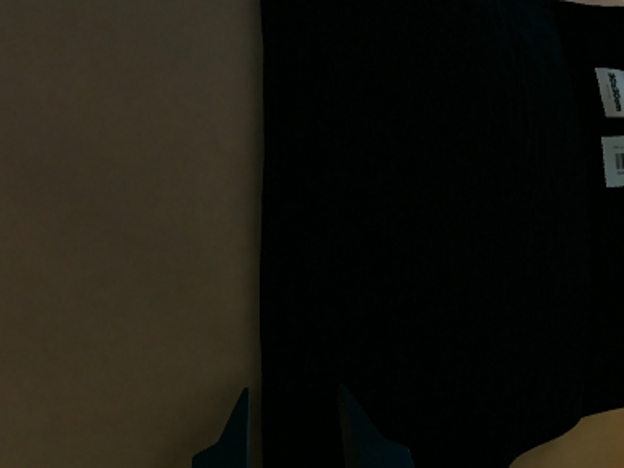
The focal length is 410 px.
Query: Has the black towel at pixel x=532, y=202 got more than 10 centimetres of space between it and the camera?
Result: Yes.
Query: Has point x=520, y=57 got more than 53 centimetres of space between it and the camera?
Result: No.
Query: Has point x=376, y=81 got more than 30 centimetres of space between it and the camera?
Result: No.
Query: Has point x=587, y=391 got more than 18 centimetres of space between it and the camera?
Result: Yes.
